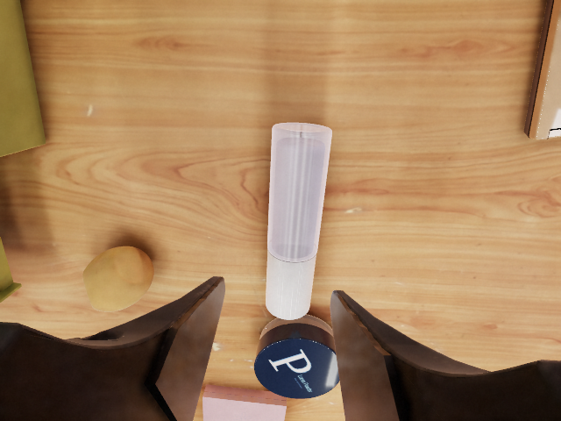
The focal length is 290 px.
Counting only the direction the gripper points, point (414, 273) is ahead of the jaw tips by 1.7in.
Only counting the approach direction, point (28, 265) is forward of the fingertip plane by 1.7in.
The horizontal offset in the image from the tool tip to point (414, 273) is 3.6in right.
